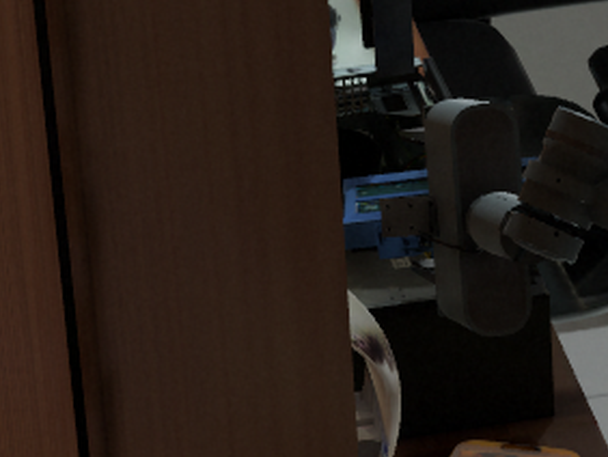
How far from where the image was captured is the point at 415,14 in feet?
15.384

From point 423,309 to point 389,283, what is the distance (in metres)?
0.060

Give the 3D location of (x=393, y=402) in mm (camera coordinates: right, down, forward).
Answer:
(61, 118, 3101)

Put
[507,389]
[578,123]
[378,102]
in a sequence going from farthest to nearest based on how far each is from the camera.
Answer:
1. [378,102]
2. [507,389]
3. [578,123]

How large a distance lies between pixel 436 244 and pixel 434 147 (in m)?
0.071

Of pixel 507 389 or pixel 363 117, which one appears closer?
pixel 507 389

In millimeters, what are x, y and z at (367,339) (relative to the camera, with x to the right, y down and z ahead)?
(43, 75, 3081)

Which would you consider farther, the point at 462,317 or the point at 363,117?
the point at 363,117

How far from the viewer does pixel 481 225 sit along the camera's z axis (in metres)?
3.062

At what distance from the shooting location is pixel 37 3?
1.752m

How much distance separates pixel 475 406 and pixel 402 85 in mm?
411

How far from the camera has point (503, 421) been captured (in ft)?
10.930

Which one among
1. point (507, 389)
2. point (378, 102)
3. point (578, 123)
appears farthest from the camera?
point (378, 102)

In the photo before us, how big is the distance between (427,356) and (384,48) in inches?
11.71

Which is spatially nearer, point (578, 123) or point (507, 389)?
point (578, 123)

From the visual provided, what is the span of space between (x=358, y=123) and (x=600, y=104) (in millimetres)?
603

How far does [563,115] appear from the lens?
2.976 m

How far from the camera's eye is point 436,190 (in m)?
3.167

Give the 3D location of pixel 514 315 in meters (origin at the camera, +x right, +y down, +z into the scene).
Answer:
(0.144, 0.060, 3.129)

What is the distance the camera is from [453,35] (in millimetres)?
4661

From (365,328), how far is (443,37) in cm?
159.8

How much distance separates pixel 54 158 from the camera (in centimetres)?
177.3

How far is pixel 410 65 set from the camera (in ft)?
11.462
